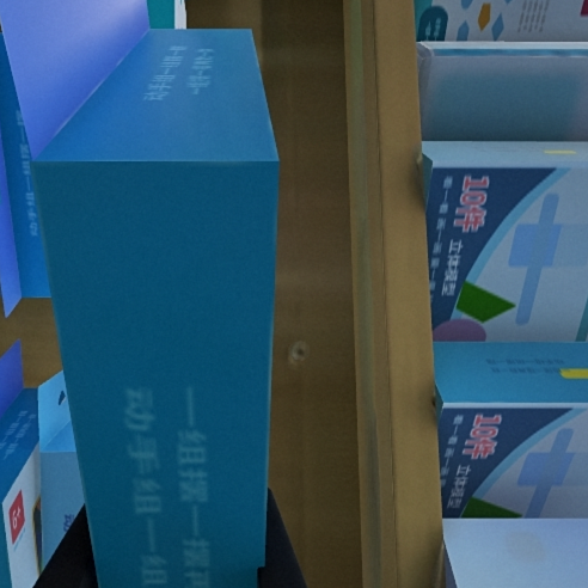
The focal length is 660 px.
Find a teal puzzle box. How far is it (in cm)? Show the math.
Pixel: (176, 402)
Endpoints: (59, 349), (273, 312)
Size in pixels = √((273 - 59)² + (349 - 312)²) = 217 px
Real size ≈ 2.6 cm
Distance from the camera = focal length · real size / size in pixels = 660 · 2.6 / 217 = 7.9 cm
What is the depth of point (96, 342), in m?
0.079
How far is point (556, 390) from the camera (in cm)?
33.4
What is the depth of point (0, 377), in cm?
32.2
